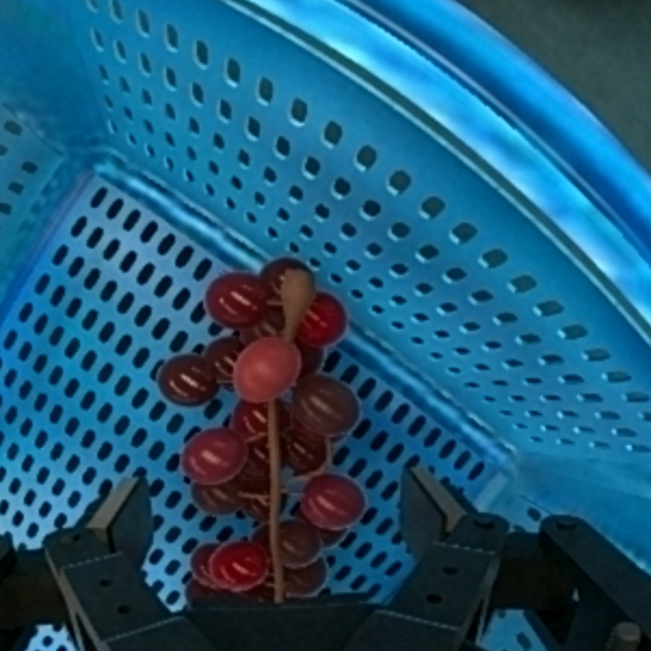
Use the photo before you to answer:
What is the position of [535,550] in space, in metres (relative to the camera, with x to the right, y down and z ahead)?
(0.047, 0.048, 0.099)

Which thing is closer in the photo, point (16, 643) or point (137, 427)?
point (16, 643)

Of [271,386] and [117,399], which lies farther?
[117,399]

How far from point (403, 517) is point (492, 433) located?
0.049 meters

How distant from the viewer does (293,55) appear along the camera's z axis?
0.075m

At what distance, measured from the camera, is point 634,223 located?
0.225ft

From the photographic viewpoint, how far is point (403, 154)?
0.082 metres

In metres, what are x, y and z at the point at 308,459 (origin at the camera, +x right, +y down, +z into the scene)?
(-0.005, 0.040, 0.150)

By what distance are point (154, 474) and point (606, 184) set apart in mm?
158

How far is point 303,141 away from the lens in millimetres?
95

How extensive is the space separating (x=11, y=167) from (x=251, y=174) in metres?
0.079

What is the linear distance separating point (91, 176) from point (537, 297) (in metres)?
0.143

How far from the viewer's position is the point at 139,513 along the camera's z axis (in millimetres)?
126

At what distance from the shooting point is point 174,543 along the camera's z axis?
0.167 meters

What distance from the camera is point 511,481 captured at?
0.173m

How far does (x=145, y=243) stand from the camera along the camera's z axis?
0.160m

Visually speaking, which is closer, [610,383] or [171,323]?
[610,383]
